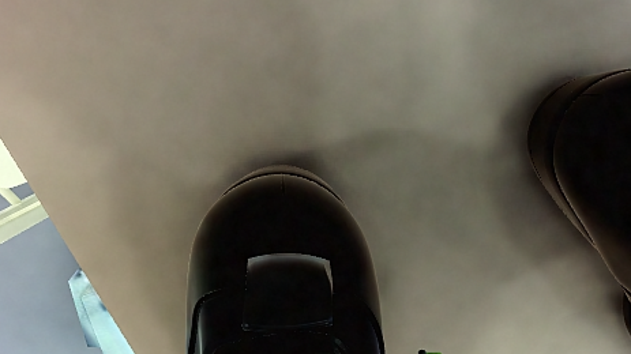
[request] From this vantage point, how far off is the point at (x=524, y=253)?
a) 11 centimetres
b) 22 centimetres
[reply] b
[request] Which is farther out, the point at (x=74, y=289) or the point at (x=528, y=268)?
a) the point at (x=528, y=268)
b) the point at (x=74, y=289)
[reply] b
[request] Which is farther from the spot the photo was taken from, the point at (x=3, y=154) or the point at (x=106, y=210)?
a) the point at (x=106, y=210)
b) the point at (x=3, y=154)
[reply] b
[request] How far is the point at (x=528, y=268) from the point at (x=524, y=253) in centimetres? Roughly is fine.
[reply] 1 centimetre
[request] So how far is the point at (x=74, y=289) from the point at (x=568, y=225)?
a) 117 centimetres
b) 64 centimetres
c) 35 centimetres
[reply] a
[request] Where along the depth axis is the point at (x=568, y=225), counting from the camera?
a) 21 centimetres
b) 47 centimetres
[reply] a
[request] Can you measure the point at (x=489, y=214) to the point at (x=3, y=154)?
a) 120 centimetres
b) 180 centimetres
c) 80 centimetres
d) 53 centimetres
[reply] c
